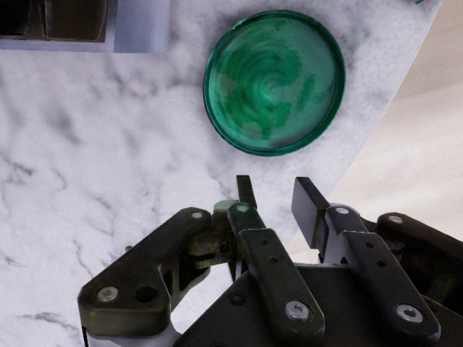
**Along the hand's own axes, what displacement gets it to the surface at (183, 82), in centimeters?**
5.1 cm left, 5.3 cm up, 5.7 cm forward

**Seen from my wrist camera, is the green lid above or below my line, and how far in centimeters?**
5.2 cm up

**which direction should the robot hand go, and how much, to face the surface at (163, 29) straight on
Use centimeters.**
5.8 cm left, 8.3 cm up

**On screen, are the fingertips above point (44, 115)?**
no

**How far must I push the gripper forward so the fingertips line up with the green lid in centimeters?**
5.2 cm

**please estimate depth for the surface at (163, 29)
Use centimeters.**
16.5 cm

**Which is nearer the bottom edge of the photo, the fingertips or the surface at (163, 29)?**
the fingertips

